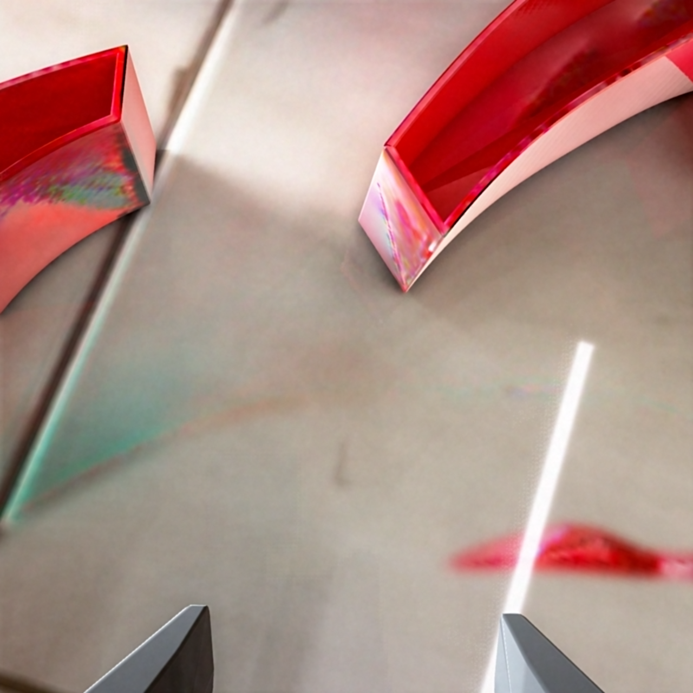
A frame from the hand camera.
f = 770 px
Q: Say which is nearer to the lens: the red letter shell at pixel <550, 91> or the point at <529, 158>.
A: point at <529, 158>
Q: Does the gap between the lens and the point at <573, 508> exceed 9.2 cm?
A: Yes.
Q: What's the camera depth reading for the point at <258, 613>? Use centimeters. Round it. Leave out the unit.
A: 17
Q: How far from the camera would you say the point at <185, 649> is? Use centimeters. Round it. Leave out the unit.
A: 10
